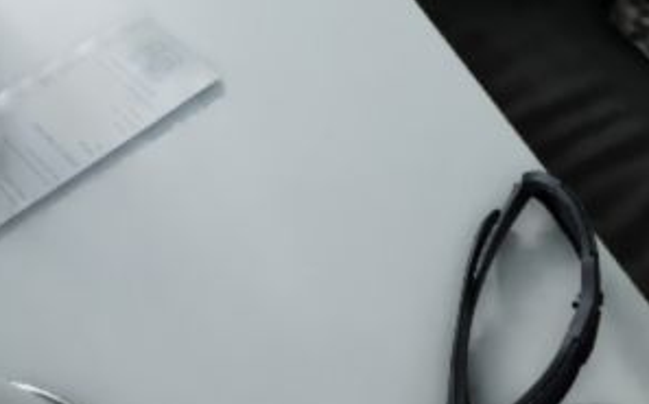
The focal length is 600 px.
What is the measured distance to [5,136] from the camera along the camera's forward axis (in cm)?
36.4

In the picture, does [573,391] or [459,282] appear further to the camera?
[459,282]

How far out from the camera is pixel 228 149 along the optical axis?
34.6cm

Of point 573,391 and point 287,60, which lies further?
point 287,60

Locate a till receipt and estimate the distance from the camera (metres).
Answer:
(84, 86), 0.378 metres

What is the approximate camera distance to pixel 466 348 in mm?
268

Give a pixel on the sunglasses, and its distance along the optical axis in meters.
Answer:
(584, 317), 0.230 meters

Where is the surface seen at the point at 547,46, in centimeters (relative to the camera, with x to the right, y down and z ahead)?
(25.1, -17.5, 64.0)

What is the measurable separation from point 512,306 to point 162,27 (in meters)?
0.282

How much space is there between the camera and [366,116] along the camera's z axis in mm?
347

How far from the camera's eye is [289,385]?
275mm

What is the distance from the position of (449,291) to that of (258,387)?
0.321 ft

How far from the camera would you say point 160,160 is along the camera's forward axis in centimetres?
34.6

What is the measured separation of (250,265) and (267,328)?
0.114 feet

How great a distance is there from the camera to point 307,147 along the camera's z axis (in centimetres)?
34.1

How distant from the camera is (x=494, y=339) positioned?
0.897 feet

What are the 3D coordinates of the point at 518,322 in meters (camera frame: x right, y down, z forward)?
(0.092, 0.057, 0.276)

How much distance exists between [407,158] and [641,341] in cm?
15.0

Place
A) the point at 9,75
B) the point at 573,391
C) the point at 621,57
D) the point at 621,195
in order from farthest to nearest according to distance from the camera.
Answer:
1. the point at 621,57
2. the point at 621,195
3. the point at 9,75
4. the point at 573,391
